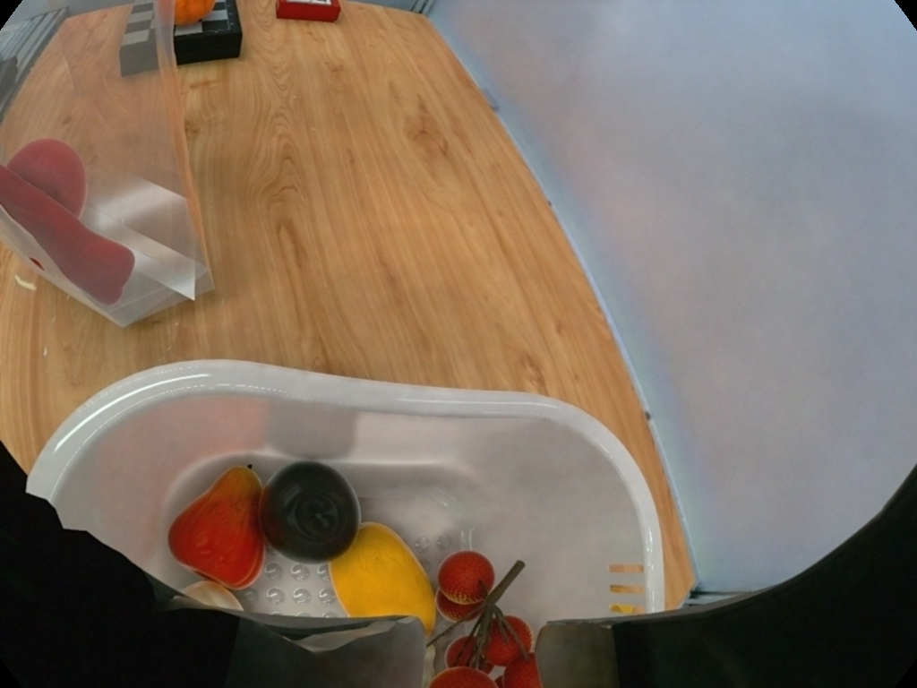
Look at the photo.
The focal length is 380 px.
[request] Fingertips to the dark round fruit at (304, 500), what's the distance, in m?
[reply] 0.145 meters
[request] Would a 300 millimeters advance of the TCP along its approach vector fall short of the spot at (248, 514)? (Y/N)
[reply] N
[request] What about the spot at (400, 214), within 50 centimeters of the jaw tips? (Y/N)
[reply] Y
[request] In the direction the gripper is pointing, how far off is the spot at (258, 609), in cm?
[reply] 11.2 centimeters
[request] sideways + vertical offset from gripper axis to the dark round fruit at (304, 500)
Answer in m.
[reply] 0.087 meters to the left / 0.032 meters down
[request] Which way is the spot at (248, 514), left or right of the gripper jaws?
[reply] left
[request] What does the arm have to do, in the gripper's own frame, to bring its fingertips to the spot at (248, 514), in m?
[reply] 0.123 meters to the left / 0.045 meters down / 0.108 meters forward
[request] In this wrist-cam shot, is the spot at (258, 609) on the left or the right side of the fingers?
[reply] left
